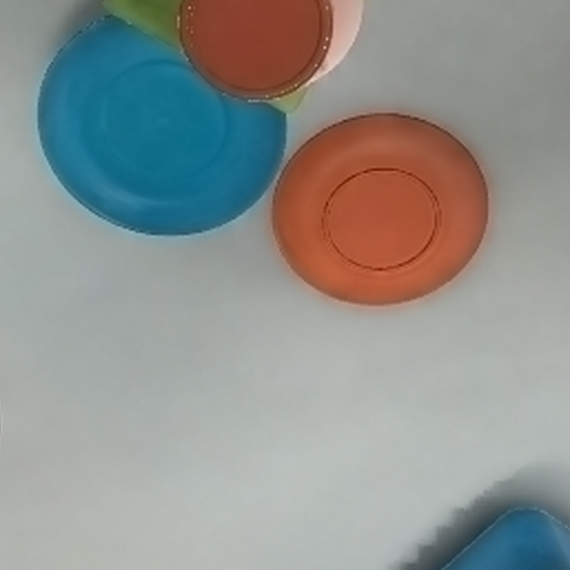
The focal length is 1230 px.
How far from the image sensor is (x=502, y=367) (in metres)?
0.600

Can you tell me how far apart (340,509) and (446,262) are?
15.7 cm

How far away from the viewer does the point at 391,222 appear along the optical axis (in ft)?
1.798

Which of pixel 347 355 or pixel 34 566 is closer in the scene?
pixel 347 355

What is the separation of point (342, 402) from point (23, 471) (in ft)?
0.541

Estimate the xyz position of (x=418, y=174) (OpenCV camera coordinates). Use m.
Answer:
(0.058, -0.049, 0.536)

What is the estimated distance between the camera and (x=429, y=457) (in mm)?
627

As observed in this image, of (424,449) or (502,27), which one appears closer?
(502,27)

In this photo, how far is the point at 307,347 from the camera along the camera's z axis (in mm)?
592

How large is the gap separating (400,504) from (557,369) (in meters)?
0.110

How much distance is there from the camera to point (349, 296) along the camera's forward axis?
0.570 m

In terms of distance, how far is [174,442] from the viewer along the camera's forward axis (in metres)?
0.619

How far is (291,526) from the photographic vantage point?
64.8cm

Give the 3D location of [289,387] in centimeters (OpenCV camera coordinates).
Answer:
(0.2, 4.9, 60.3)

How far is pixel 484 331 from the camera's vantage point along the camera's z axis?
1.933ft

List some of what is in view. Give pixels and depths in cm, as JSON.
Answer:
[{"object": "orange plate", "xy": [411, 238], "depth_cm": 55.2}]

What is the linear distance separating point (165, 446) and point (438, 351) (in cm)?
14.4

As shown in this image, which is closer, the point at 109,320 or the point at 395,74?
the point at 395,74
